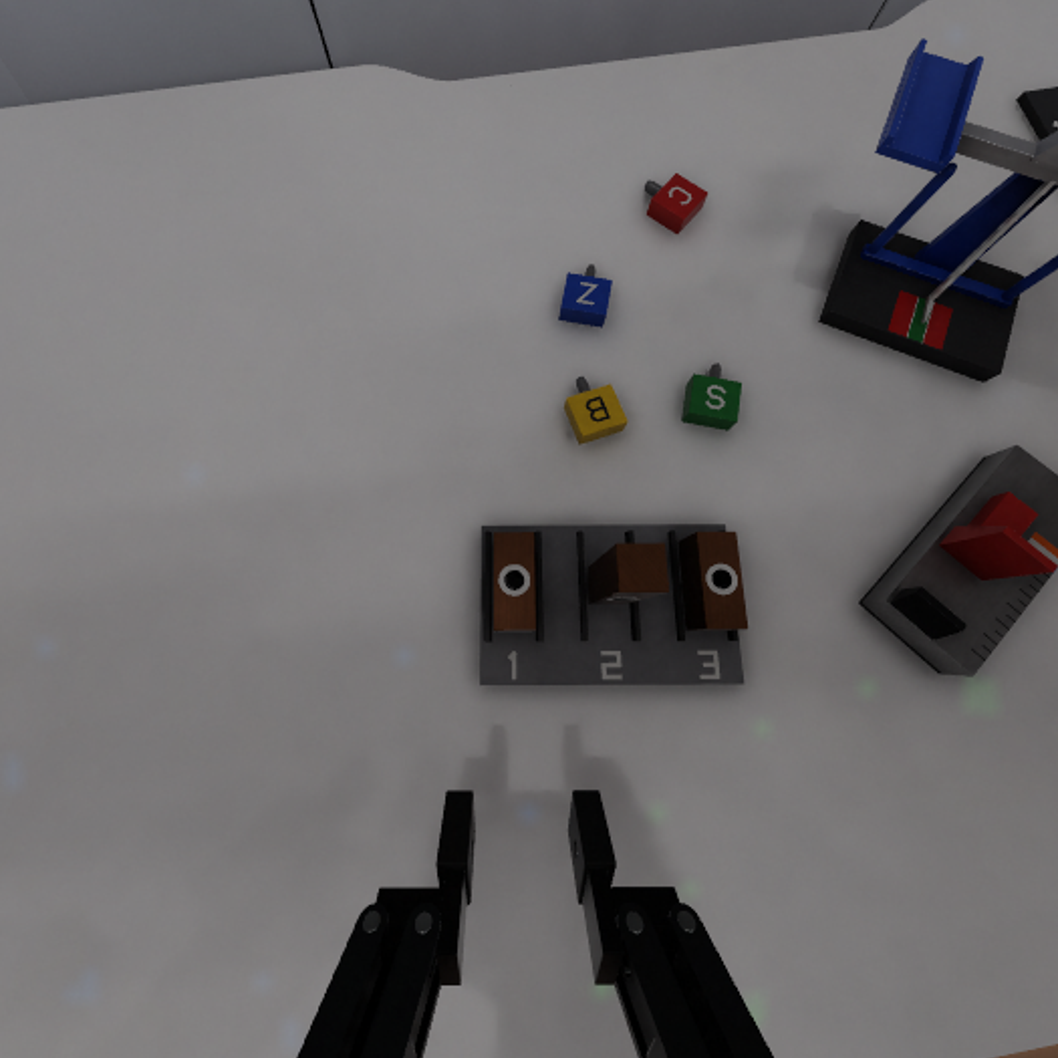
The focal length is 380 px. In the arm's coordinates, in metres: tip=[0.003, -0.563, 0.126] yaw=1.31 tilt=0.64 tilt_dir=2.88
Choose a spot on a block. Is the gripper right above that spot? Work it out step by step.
Block: at (518, 579)
Where the gripper would land: (514, 739)
Error right in the image ≈ 0.002 m
Error up in the image ≈ 0.075 m
Image right, in the arm's axes = (cos(yaw), sin(yaw)) = (cos(1.31), sin(1.31)) = (0.258, 0.966)
Image up, in the arm's axes = (-sin(yaw), cos(yaw)) = (-0.966, 0.258)
Move = error right × image right + error up × image up = 0.002 × (0.258, 0.966) + 0.075 × (-0.966, 0.258) = (-0.072, 0.021) m
Target = tip + move = (0.003, -0.563) + (-0.072, 0.021) = (-0.069, -0.542) m
Distance to move = √((-0.072)² + 0.021²) = 0.075 m
Lined up (within 0.02 m)? 0.075 ≥ 0.02, so no
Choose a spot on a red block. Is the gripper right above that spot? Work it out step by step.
Red block: at (672, 212)
Where the gripper would land: (514, 739)
Error right in the image ≈ 0.094 m
Error up in the image ≈ 0.296 m
Image right, in the arm's axes = (cos(yaw), sin(yaw)) = (cos(1.31), sin(1.31)) = (0.258, 0.966)
Image up, in the arm's axes = (-sin(yaw), cos(yaw)) = (-0.966, 0.258)
Move = error right × image right + error up × image up = 0.094 × (0.258, 0.966) + 0.296 × (-0.966, 0.258) = (-0.262, 0.167) m
Target = tip + move = (0.003, -0.563) + (-0.262, 0.167) = (-0.259, -0.396) m
Distance to move = √((-0.262)² + 0.167²) = 0.311 m
Lined up (within 0.02 m)? 0.311 ≥ 0.02, so no
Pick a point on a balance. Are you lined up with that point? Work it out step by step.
Balance: at (907, 285)
Where the gripper would land: (514, 739)
Error right in the image ≈ 0.225 m
Error up in the image ≈ 0.246 m
Image right, in the arm's axes = (cos(yaw), sin(yaw)) = (cos(1.31), sin(1.31)) = (0.258, 0.966)
Image up, in the arm's axes = (-sin(yaw), cos(yaw)) = (-0.966, 0.258)
Move = error right × image right + error up × image up = 0.225 × (0.258, 0.966) + 0.246 × (-0.966, 0.258) = (-0.180, 0.281) m
Target = tip + move = (0.003, -0.563) + (-0.180, 0.281) = (-0.177, -0.282) m
Distance to move = √((-0.180)² + 0.281²) = 0.334 m
Lined up (within 0.02 m)? 0.334 ≥ 0.02, so no
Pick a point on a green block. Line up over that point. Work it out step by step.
Green block: at (702, 389)
Where the gripper would land: (514, 739)
Error right in the image ≈ 0.101 m
Error up in the image ≈ 0.178 m
Image right, in the arm's axes = (cos(yaw), sin(yaw)) = (cos(1.31), sin(1.31)) = (0.258, 0.966)
Image up, in the arm's axes = (-sin(yaw), cos(yaw)) = (-0.966, 0.258)
Move = error right × image right + error up × image up = 0.101 × (0.258, 0.966) + 0.178 × (-0.966, 0.258) = (-0.146, 0.143) m
Target = tip + move = (0.003, -0.563) + (-0.146, 0.143) = (-0.143, -0.420) m
Distance to move = √((-0.146)² + 0.143²) = 0.204 m
Lined up already (within 0.02 m)? 0.204 ≥ 0.02, so no
